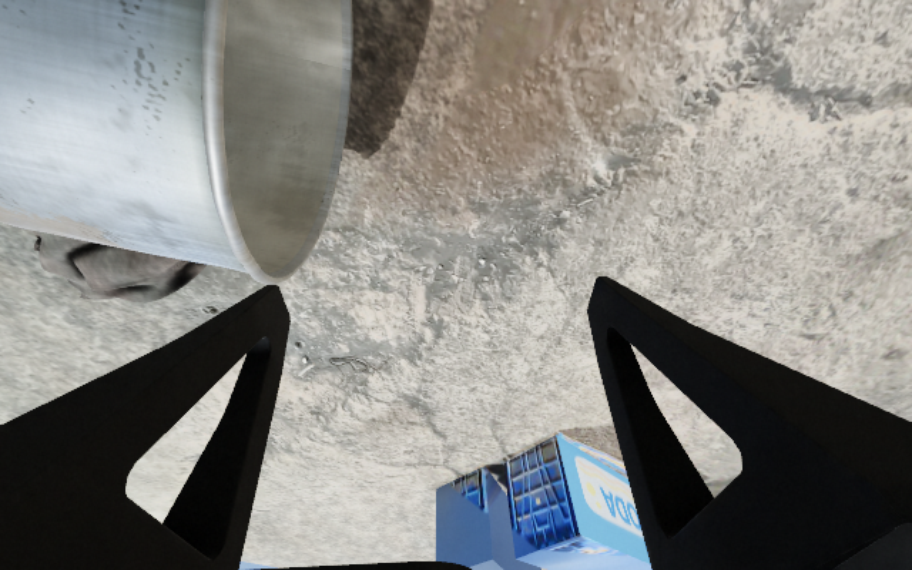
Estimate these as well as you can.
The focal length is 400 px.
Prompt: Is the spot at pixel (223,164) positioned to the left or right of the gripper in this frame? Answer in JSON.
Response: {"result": "left"}

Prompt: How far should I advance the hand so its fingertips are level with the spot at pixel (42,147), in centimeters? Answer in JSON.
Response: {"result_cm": 9.7}

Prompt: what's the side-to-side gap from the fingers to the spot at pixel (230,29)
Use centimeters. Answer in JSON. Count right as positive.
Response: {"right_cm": -18.1}

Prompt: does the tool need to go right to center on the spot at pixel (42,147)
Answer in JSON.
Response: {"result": false}

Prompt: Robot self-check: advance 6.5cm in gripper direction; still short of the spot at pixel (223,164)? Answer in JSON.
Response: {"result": true}

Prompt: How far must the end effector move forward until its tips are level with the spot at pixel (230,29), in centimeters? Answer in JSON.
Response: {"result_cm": 33.7}

